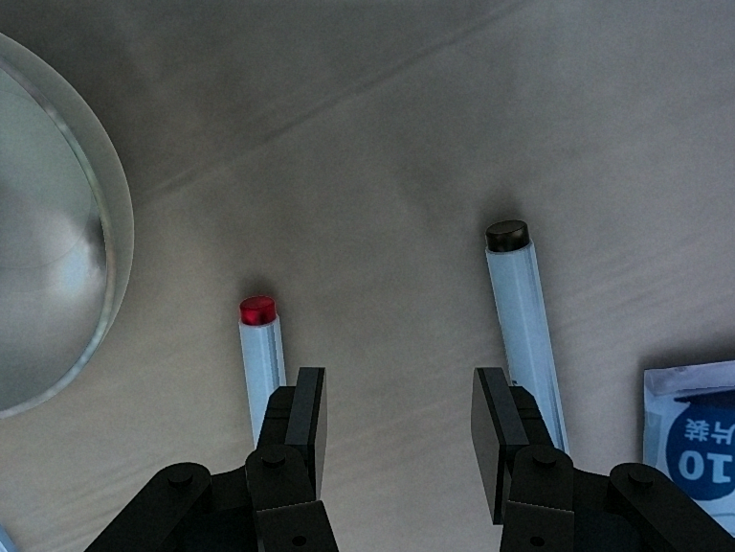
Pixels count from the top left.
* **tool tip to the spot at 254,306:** 0.07 m
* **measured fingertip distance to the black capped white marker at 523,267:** 0.06 m
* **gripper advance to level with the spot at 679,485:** 0.03 m
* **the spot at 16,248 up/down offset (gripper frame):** up by 0.02 m
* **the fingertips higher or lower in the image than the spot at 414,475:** higher
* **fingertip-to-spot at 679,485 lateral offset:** right by 0.09 m
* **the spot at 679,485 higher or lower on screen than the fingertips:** lower
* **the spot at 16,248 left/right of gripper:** left
